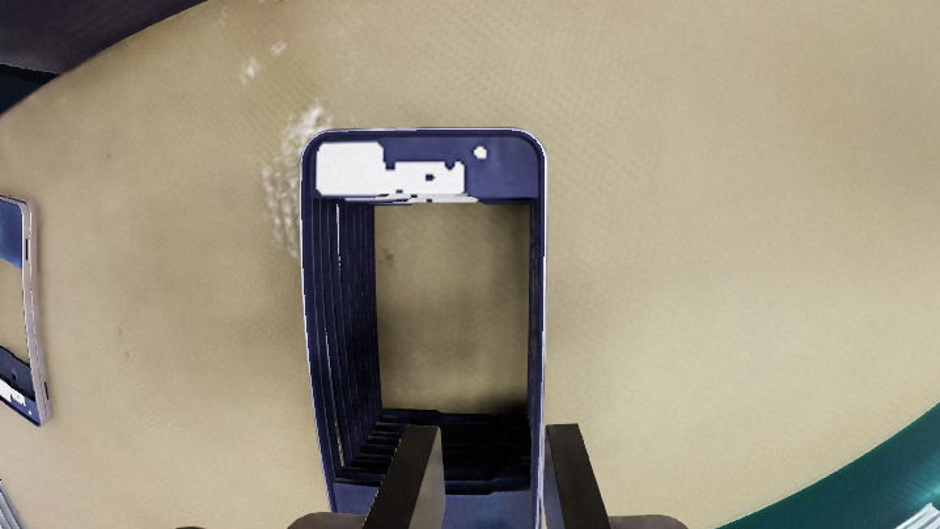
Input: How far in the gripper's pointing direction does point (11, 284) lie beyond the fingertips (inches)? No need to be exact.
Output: About 4 in.
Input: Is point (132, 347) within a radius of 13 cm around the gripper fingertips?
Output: No.
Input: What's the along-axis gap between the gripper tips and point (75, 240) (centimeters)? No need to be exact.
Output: About 11 cm.
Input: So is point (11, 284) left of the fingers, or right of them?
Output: Left.
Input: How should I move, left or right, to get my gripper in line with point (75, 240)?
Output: Left.
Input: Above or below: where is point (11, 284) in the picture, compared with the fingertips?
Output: Above.
